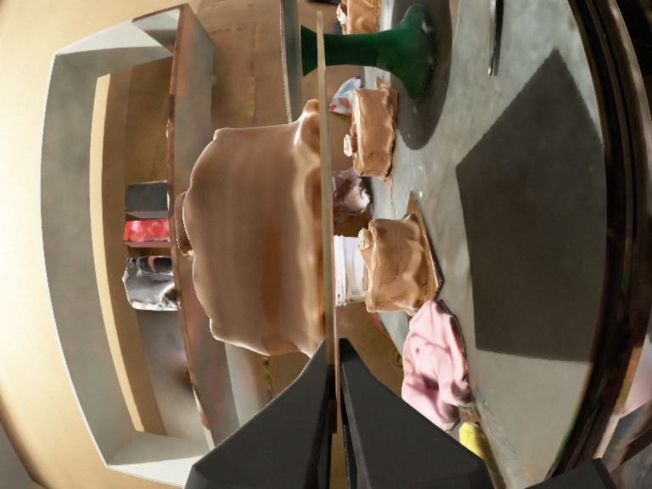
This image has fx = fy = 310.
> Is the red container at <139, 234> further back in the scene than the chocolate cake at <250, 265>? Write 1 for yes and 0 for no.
1
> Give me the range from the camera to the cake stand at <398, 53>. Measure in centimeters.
~32.9 cm
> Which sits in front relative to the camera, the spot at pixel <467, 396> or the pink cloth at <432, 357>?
the spot at pixel <467, 396>
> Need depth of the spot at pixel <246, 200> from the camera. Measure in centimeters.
~11.7 cm
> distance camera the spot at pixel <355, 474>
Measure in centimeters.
~7.5 cm
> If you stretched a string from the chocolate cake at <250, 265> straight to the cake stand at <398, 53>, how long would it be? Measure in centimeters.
~34.5 cm
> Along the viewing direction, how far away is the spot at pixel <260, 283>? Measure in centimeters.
~11.8 cm
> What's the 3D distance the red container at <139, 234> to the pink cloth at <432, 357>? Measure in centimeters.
~73.3 cm
